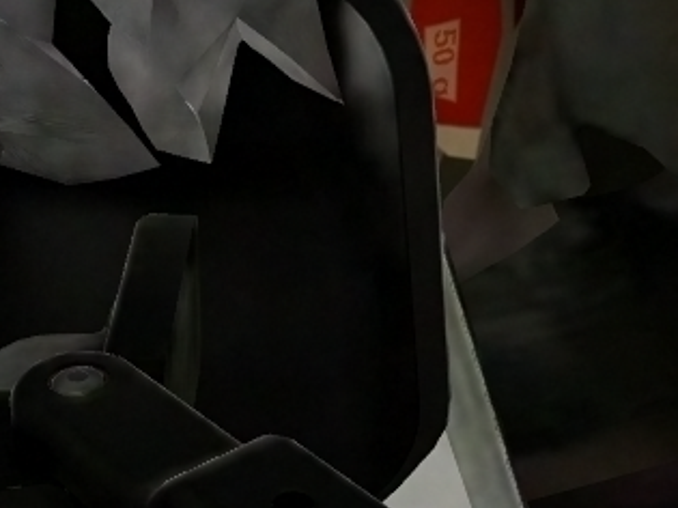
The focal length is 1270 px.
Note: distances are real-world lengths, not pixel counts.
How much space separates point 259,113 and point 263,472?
295mm

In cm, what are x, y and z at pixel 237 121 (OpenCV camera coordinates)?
(-3.1, -4.0, 38.2)

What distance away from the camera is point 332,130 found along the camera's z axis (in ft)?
1.21

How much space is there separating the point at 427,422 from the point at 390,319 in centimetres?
3.7

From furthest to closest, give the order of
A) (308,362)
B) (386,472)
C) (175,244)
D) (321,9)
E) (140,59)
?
(321,9) → (140,59) → (308,362) → (386,472) → (175,244)

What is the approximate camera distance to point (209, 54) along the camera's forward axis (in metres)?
0.34

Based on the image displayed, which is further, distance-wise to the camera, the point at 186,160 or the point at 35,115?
the point at 186,160

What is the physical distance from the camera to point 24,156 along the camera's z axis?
0.36 meters

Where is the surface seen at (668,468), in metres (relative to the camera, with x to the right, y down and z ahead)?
(0.128, 0.083, 0.504)

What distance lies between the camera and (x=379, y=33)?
0.20 metres

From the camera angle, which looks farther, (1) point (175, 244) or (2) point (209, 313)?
(2) point (209, 313)

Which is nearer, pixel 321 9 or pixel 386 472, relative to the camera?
pixel 386 472

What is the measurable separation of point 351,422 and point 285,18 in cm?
12.0

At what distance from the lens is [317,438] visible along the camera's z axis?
0.27 metres

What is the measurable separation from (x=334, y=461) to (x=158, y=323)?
13.9 centimetres

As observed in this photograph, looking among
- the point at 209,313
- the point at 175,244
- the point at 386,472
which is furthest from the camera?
the point at 209,313

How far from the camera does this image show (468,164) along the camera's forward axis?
62.4cm

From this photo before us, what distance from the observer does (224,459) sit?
0.312 ft

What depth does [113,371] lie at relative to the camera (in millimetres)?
113

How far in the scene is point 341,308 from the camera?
0.30 metres

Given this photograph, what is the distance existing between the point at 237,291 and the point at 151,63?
0.07 m

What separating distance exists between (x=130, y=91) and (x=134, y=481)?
0.26m

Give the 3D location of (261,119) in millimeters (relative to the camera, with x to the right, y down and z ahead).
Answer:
(-23, -41, 382)
